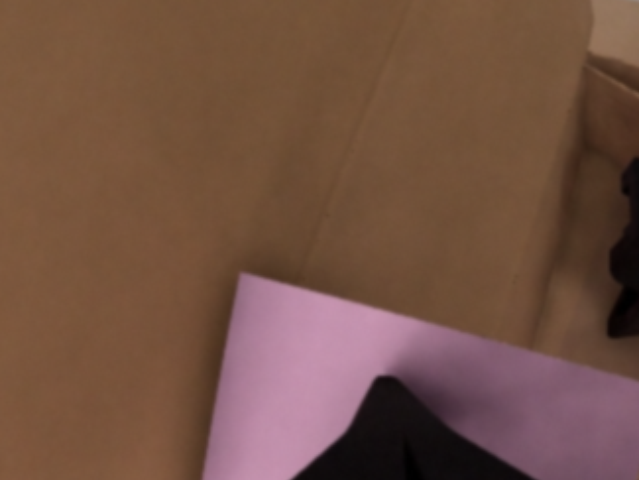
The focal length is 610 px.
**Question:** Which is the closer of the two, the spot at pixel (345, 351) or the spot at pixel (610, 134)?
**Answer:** The spot at pixel (345, 351).

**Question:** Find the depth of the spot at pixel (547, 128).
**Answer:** Around 28.5 centimetres.

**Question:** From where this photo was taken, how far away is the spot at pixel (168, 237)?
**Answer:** Around 13.0 centimetres.

